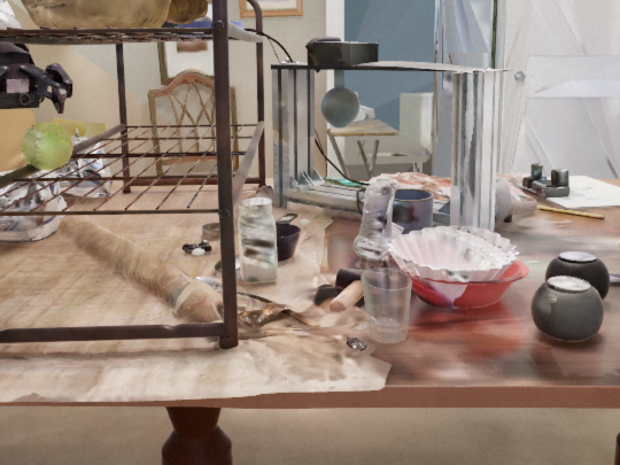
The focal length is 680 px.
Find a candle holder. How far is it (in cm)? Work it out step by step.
Position in the image: (584, 314)
Edges: (530, 308), (603, 316)
Apparent size = √((603 − 530)² + (316 − 308)²) = 73 px
Physical size ≈ 6.9 cm
Distance from the camera = focal length × physical size ÷ apparent size = 680 × 6.9 ÷ 73 = 64.3 cm
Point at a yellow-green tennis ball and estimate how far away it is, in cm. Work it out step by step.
Position in the image: (45, 154)
Edges: (24, 134), (69, 157)
Apparent size = √((69 − 24)² + (157 − 134)²) = 51 px
Physical size ≈ 6.3 cm
Distance from the camera = focal length × physical size ÷ apparent size = 680 × 6.3 ÷ 51 = 84.0 cm
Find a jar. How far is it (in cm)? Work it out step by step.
Position in the image: (254, 270)
Edges: (255, 197), (259, 282)
Apparent size = √((259 − 255)² + (282 − 197)²) = 85 px
Physical size ≈ 10.7 cm
Distance from the camera = focal length × physical size ÷ apparent size = 680 × 10.7 ÷ 85 = 85.6 cm
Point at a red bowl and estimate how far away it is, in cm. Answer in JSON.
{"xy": [477, 289], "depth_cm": 74.9}
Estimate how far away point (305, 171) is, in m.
1.297
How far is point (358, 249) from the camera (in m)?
0.897
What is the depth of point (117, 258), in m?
0.945
